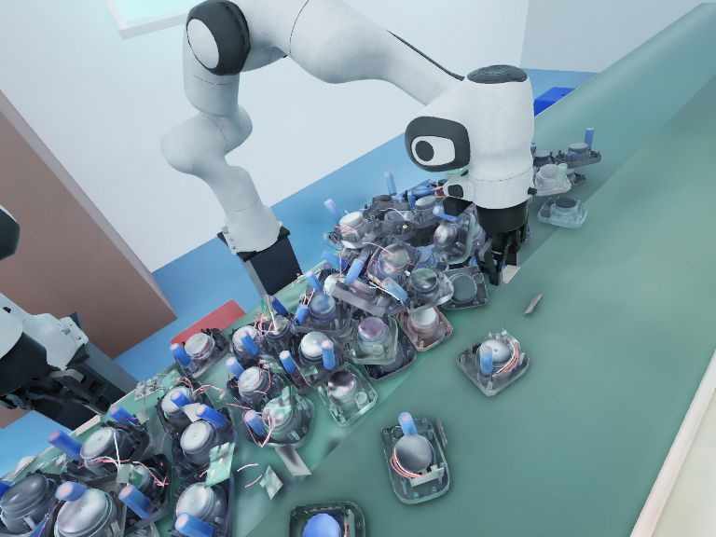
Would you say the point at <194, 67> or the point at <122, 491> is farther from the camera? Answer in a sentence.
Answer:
The point at <194, 67> is farther.
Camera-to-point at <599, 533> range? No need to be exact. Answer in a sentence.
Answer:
It's 44 cm away.
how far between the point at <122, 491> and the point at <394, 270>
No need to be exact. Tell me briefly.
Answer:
approx 57 cm
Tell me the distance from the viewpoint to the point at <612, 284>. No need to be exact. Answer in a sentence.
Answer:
That's 72 cm.
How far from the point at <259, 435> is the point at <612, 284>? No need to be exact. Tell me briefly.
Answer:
Around 79 cm.
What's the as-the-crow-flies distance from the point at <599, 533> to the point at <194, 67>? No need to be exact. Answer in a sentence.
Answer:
It comes to 100 cm.
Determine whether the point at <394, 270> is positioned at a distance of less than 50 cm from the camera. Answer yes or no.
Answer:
no
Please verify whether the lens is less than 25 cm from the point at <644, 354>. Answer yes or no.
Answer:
no
